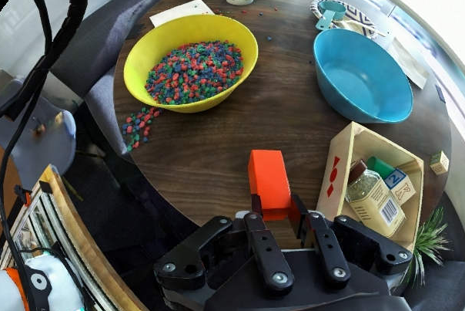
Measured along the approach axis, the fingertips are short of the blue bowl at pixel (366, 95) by 0.161 m.
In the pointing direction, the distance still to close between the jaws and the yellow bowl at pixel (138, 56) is 0.117 m.
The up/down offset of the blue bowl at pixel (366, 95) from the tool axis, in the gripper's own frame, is 0.122 m up.
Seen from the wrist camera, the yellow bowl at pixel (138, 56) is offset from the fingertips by 0.174 m to the left.
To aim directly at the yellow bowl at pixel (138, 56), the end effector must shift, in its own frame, up.
